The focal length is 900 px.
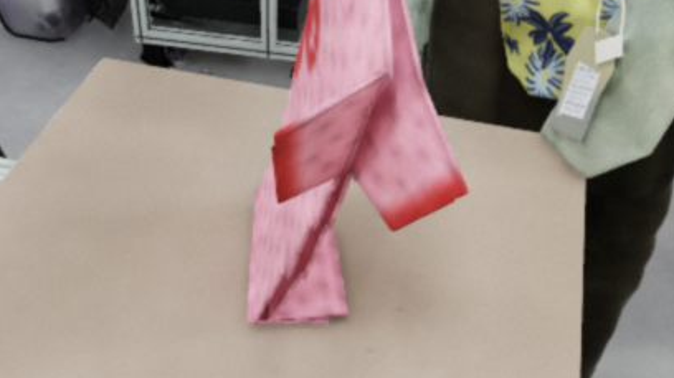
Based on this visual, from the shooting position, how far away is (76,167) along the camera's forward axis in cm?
96.2

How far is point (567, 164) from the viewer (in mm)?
1001

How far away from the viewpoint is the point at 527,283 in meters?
0.857

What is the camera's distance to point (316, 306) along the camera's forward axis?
812 millimetres

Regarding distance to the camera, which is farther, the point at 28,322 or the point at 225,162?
the point at 225,162

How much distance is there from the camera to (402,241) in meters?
0.894

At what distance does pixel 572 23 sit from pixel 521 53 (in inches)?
3.45

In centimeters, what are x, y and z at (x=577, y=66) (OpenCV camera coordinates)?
(26.5, -13.5, 97.4)

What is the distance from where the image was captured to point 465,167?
98.9cm

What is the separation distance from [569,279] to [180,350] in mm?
372

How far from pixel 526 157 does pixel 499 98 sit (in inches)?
7.01

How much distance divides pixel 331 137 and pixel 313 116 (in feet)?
0.146

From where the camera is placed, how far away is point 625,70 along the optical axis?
947mm

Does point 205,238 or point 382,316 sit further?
point 205,238

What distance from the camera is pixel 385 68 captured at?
56.6 centimetres

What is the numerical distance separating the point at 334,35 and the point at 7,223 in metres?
0.423

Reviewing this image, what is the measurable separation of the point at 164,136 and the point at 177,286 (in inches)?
9.09

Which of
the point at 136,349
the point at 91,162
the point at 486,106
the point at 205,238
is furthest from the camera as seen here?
the point at 486,106

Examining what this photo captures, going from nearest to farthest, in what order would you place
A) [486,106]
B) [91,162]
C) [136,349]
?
[136,349] → [91,162] → [486,106]

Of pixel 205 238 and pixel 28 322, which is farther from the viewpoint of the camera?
pixel 205 238

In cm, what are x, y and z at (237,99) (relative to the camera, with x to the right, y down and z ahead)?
(-11.7, -10.5, 106.8)

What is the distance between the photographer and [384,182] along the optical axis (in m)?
0.642

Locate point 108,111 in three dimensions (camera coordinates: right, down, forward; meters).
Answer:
(-0.260, -0.088, 1.040)
